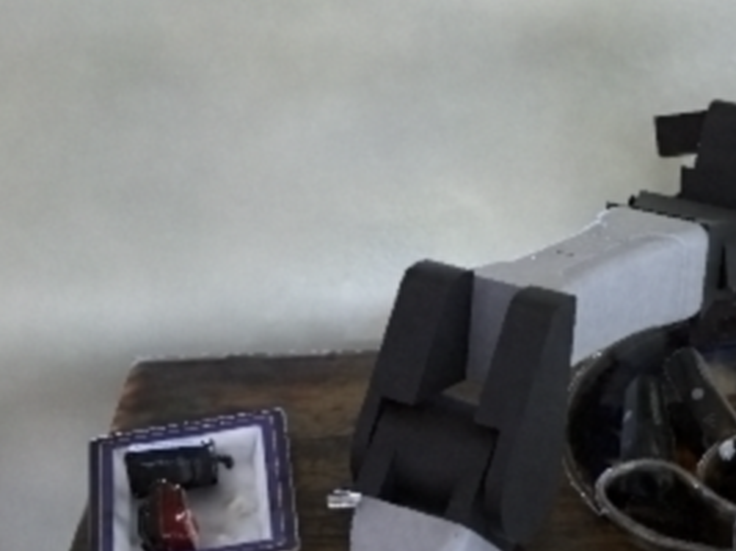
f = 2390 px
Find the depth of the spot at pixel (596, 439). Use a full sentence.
The photo places the spot at pixel (596, 439) at a depth of 5.4 ft.

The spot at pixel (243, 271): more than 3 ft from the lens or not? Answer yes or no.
yes

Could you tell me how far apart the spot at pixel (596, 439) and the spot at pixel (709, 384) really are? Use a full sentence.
The distance from the spot at pixel (596, 439) to the spot at pixel (709, 384) is 0.3 ft.

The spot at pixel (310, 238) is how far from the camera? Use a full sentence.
The distance from the camera to the spot at pixel (310, 238) is 5.8 ft.

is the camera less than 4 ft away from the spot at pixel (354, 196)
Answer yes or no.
no

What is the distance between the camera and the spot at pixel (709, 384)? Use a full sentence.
Looking through the camera, the spot at pixel (709, 384) is about 5.4 ft away.

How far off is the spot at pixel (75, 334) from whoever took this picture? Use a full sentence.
The distance from the camera to the spot at pixel (75, 334) comes out to 6.0 ft.

